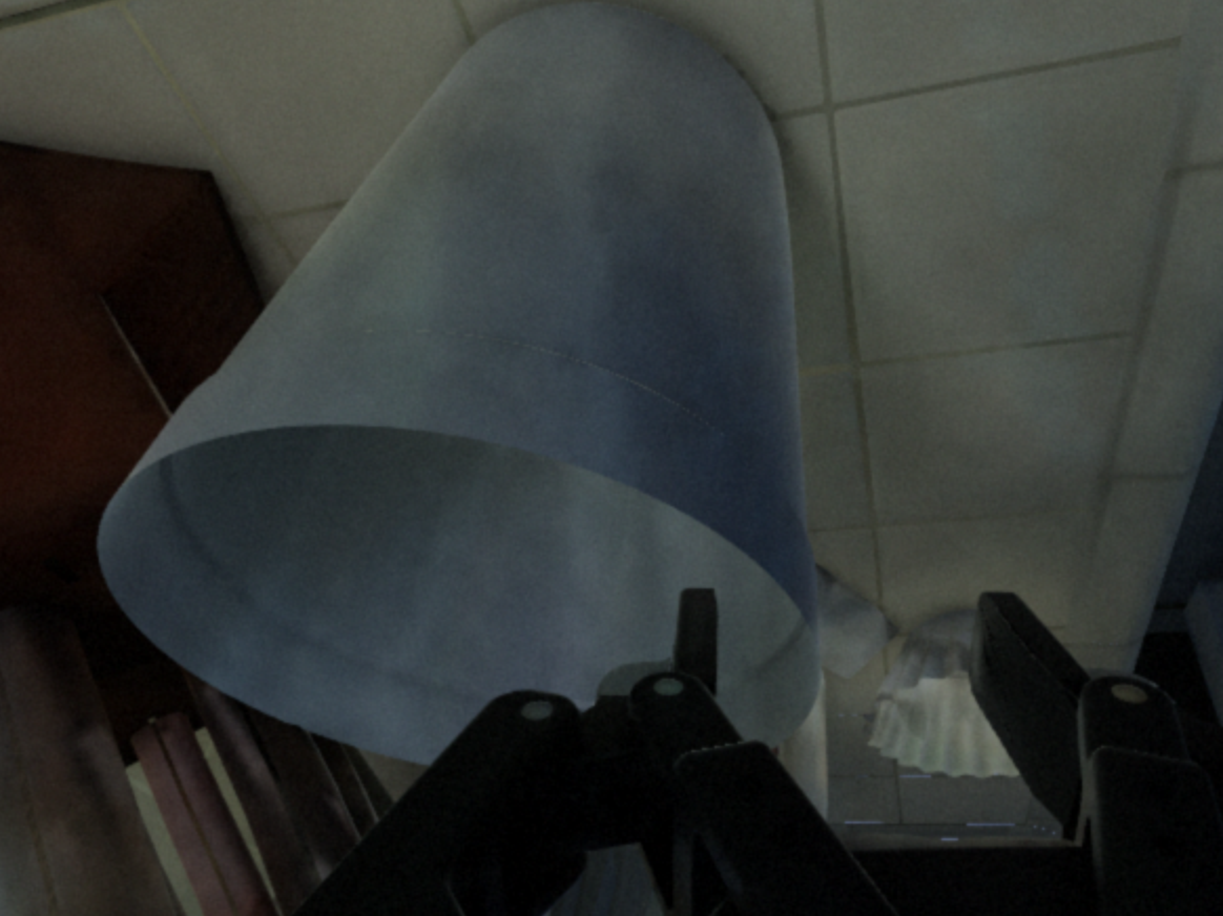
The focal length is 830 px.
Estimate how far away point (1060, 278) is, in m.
0.318
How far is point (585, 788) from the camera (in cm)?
11.4
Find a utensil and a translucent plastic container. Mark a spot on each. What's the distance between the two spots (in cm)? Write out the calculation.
Utensil: pixel (223, 847), depth ≈ 23.4 cm
Translucent plastic container: pixel (322, 543), depth ≈ 22.8 cm
Difference across the image ≈ 9.2 cm
Depth difference = 23.4 - 22.8 = 0.6 cm
Total distance = sqrt(difference across the image^2 + depth difference^2) = sqrt(9.2^2 + 0.6^2) = 9.2 cm
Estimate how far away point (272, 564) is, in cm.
21.2
